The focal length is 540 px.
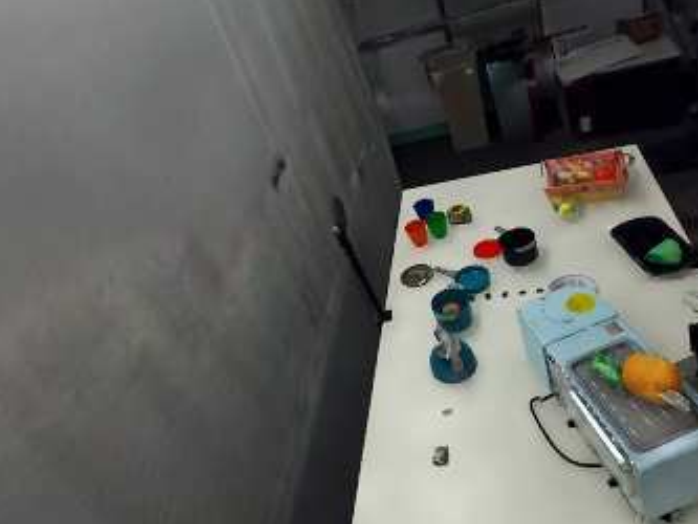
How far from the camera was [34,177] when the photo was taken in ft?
2.99

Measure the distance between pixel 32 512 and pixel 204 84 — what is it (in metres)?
1.06

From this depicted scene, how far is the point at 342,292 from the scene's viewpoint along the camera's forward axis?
7.337 ft

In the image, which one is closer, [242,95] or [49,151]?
[49,151]

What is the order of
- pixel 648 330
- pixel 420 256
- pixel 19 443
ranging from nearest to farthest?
1. pixel 19 443
2. pixel 648 330
3. pixel 420 256

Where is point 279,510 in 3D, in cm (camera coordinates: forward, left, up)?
(149.6, 18.5, -66.3)

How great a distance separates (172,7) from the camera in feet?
4.50

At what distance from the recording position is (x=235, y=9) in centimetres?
168.5

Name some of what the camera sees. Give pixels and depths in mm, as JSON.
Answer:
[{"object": "grey tray", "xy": [621, 413], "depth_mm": 1007}, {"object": "black tray", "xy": [657, 229], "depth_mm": 1600}, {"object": "teal pot", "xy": [464, 317], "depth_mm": 1523}, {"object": "picnic basket", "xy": [592, 160], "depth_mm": 1847}, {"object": "orange pineapple plush", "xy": [661, 390], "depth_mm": 949}]

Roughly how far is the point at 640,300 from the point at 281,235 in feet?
3.52

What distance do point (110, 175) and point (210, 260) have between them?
1.188ft

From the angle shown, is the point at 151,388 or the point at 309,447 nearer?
the point at 151,388

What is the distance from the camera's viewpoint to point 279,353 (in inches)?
64.50

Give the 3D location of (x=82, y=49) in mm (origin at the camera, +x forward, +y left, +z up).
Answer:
(1053, 529, 424)

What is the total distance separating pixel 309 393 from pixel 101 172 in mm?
1004

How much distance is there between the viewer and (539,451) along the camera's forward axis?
1214 mm

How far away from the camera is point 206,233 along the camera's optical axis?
136.9 centimetres

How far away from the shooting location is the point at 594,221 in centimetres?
172.4
